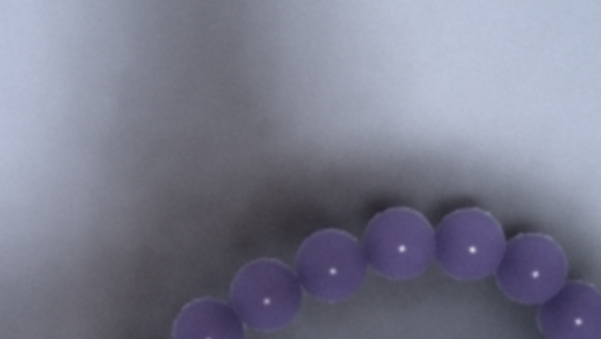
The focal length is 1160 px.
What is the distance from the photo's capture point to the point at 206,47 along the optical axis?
16.0cm

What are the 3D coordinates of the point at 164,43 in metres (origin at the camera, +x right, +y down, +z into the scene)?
(-0.019, -0.017, 0.160)

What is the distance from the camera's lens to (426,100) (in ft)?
0.531

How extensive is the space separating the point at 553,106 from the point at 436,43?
0.018 meters

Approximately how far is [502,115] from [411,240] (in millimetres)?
25

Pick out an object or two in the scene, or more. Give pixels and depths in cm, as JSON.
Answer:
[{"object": "purple bead bracelet", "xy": [405, 229], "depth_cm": 15.0}]

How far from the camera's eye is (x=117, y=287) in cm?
16.4

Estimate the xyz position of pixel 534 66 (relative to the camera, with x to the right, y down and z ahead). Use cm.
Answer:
(3.2, -1.4, 16.2)

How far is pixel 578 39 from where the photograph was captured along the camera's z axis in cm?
16.1

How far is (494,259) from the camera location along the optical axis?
152 millimetres

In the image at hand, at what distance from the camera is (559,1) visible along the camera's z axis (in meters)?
0.161

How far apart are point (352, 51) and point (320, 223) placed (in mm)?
24

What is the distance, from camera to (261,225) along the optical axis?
0.536ft

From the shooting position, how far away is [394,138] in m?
0.162

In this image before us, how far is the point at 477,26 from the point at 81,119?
56 millimetres
